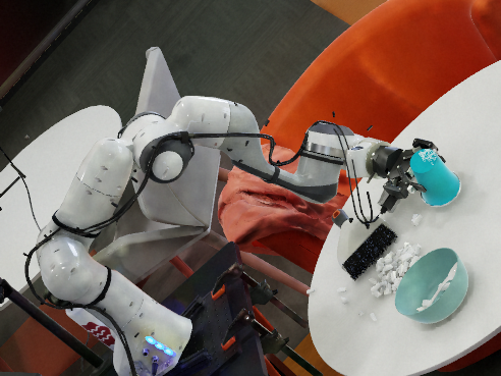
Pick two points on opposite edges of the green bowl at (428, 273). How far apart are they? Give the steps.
Actual size ≈ 16.1 cm
Edge pixels: (405, 316), (461, 260)
Apparent size = sqrt((461 - 405)^2 + (316 - 260)^2) = 79 px
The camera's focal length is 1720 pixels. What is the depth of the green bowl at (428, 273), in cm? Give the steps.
Depth = focal length * actual size / apparent size = 1720 * 16.1 / 79 = 350.5 cm
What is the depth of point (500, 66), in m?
4.040
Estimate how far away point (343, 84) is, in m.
4.715
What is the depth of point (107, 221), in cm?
371.5
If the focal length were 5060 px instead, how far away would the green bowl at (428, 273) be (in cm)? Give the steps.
Depth = focal length * actual size / apparent size = 5060 * 16.1 / 79 = 1031.2 cm
